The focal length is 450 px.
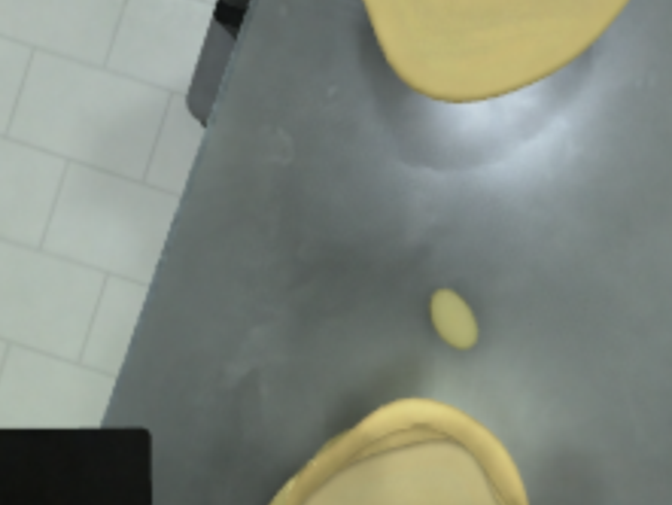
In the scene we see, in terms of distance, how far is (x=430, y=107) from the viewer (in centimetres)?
14.4

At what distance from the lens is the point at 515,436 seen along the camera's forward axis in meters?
0.137

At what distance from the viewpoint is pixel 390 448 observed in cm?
12.0

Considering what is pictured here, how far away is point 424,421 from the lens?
4.87 inches

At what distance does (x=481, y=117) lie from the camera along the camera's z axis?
13.9 centimetres

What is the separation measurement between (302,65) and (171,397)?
0.116 metres

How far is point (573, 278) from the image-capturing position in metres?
0.132

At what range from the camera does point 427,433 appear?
4.71 inches

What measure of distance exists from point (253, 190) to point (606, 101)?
0.389ft

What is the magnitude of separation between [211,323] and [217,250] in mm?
24

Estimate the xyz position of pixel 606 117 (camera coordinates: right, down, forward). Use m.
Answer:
(0.089, -0.045, 0.128)

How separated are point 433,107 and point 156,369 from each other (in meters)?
0.124

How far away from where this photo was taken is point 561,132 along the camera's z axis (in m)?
0.132

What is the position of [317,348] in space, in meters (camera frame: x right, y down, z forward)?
(-0.002, 0.031, 0.154)

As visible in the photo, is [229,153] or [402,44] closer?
[402,44]
